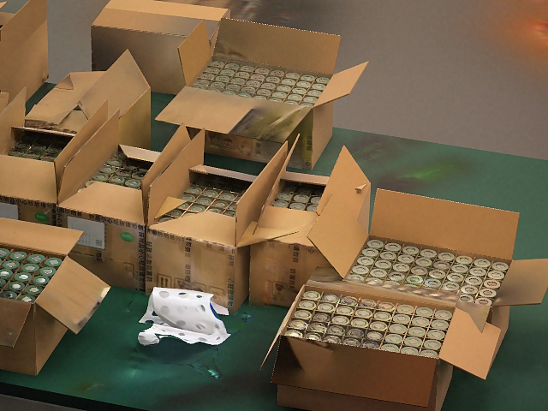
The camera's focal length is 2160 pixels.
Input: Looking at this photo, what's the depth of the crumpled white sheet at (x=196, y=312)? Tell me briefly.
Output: In camera coordinates, the crumpled white sheet at (x=196, y=312) has a depth of 4.20 m.
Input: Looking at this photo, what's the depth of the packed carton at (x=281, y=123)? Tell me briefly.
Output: In camera coordinates, the packed carton at (x=281, y=123) has a depth of 4.69 m.
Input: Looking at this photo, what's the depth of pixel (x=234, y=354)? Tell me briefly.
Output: In camera coordinates, pixel (x=234, y=354) has a depth of 4.14 m.
